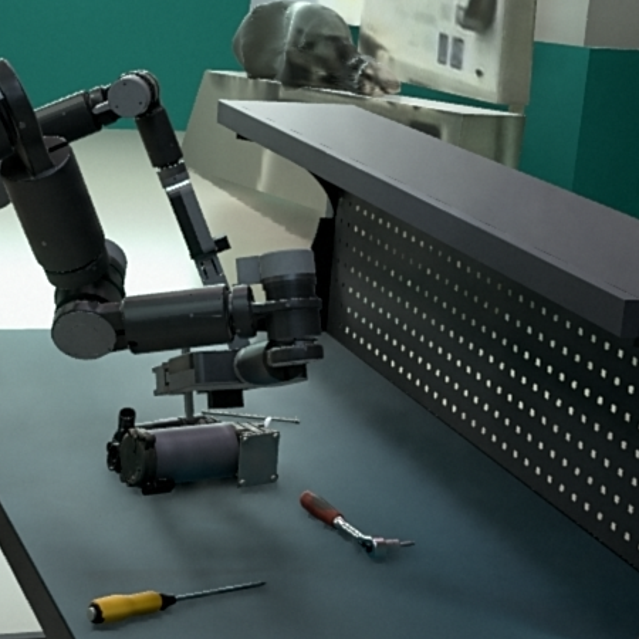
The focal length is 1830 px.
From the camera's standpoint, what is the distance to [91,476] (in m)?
2.506

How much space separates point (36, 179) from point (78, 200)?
0.197ft

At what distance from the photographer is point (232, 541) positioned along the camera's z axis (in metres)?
2.308

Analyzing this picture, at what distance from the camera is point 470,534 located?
2408mm

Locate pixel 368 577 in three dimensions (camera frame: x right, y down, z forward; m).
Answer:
(0.060, 0.315, 2.230)

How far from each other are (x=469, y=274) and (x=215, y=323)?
914 millimetres

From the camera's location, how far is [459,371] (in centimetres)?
284.6

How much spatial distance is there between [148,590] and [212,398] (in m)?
0.246

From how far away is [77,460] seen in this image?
101.01 inches

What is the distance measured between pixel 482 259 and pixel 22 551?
2.199 ft

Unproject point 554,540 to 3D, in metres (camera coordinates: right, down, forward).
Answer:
(0.311, 0.292, 2.414)

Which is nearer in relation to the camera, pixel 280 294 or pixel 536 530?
pixel 280 294

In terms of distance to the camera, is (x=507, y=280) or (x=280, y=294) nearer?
(x=280, y=294)

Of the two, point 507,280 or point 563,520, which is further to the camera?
point 507,280

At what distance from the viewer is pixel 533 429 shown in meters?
2.608

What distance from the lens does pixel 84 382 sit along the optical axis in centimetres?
294.9

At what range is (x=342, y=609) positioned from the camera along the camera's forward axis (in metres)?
2.123
